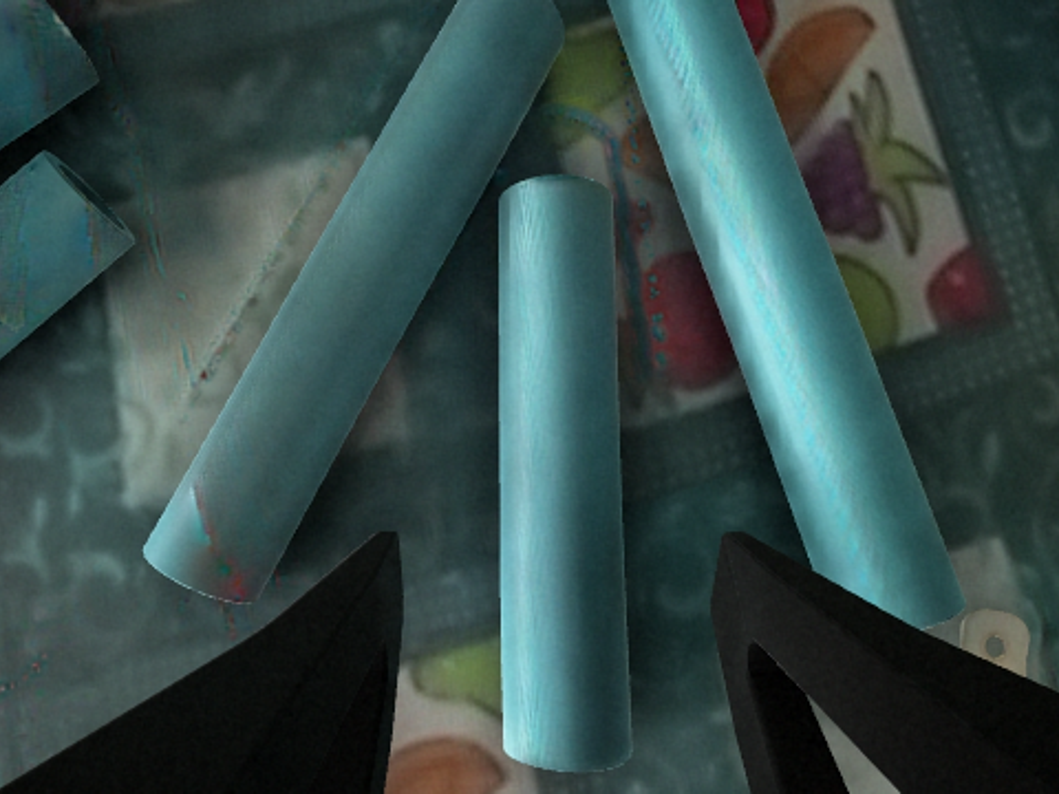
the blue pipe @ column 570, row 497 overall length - 9.6cm.
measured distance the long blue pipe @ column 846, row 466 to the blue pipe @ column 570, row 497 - 4.5cm.
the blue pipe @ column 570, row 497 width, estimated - 2.0cm.
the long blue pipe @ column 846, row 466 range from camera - 11.9cm.
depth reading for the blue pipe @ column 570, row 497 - 11.8cm.
